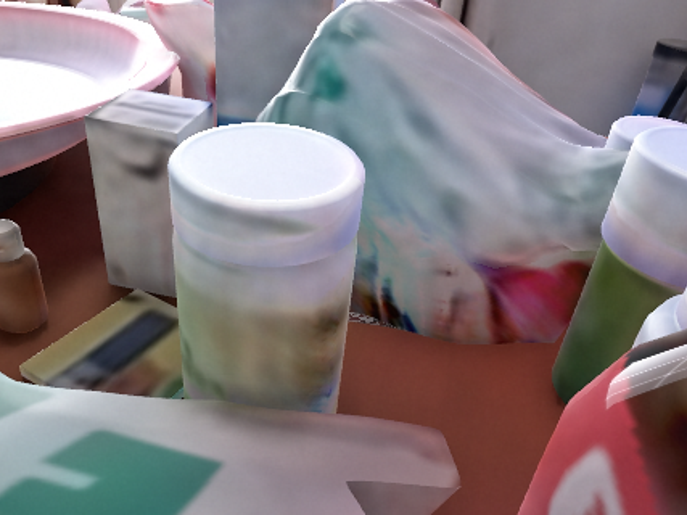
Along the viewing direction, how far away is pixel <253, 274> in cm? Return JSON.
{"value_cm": 14.8}

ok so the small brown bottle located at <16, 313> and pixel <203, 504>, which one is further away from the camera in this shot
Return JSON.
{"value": "small brown bottle located at <16, 313>"}

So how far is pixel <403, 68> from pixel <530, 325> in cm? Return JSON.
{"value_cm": 11.4}

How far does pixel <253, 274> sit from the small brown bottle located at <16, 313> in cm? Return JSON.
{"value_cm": 12.3}

